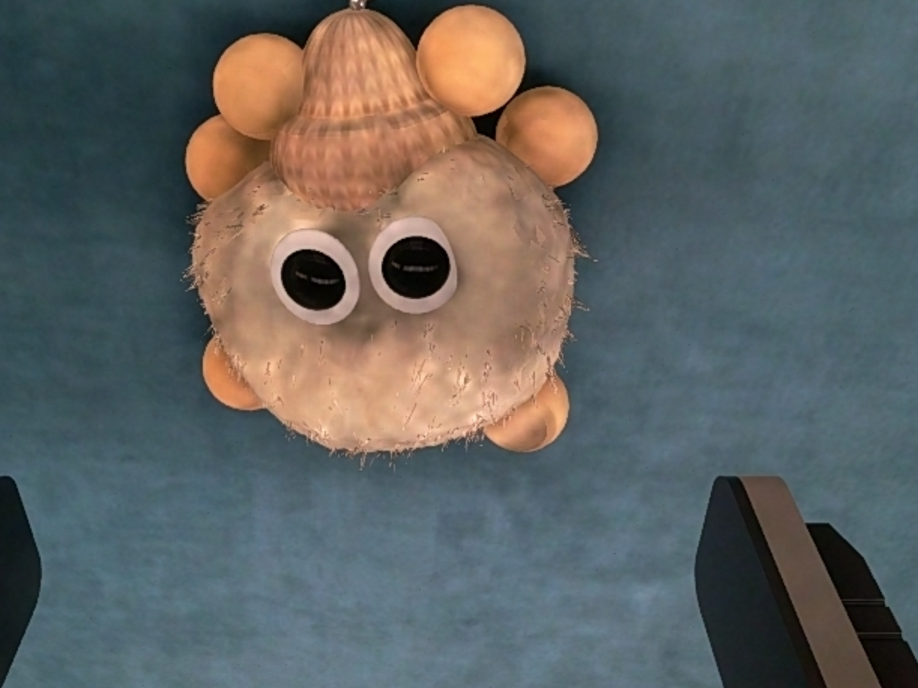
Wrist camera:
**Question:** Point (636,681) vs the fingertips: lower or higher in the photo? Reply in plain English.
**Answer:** In the photo, point (636,681) appears lower than the fingertips.

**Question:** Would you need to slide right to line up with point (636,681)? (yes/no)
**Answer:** yes

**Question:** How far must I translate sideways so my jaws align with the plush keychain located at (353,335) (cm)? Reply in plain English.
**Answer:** To line the gripper up with the plush keychain, it needs to move 0.4 cm left.

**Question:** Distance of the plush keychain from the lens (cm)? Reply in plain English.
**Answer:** The distance between the camera and the plush keychain comes out to 15.0 cm.

